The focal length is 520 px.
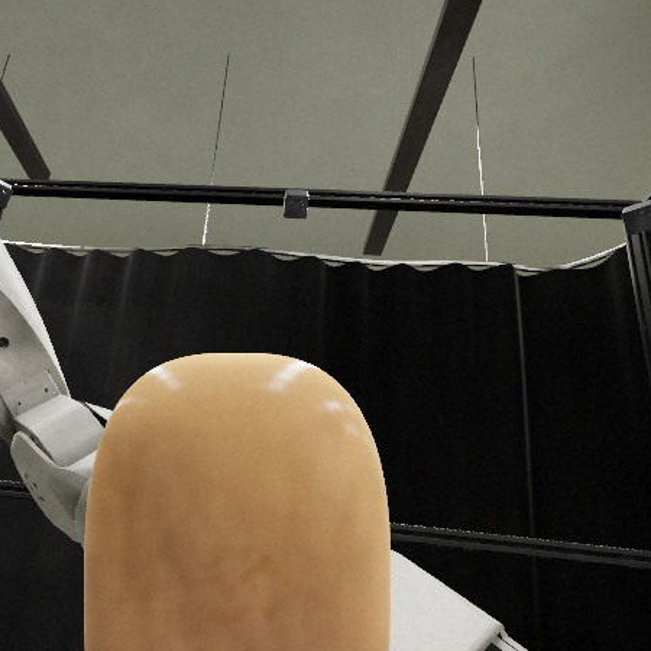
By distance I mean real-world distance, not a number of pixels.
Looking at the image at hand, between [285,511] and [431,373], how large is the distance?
6.384 feet

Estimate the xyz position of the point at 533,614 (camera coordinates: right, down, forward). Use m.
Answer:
(0.568, 0.883, 1.634)

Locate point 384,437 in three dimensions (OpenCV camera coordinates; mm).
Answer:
(155, 418, 1865)

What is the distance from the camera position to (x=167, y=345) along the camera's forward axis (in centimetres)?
183.1

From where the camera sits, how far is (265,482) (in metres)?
0.084

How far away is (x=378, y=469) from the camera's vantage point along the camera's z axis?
0.314 ft

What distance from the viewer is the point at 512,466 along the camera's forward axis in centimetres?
181.9

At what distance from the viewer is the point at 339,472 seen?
0.089 m

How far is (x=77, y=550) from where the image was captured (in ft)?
4.944

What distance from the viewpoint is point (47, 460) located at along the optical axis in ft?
1.256

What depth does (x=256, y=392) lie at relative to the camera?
9.0cm

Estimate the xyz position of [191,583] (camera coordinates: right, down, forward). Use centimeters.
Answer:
(-2.4, 4.4, 7.9)

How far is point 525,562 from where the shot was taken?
1.689m
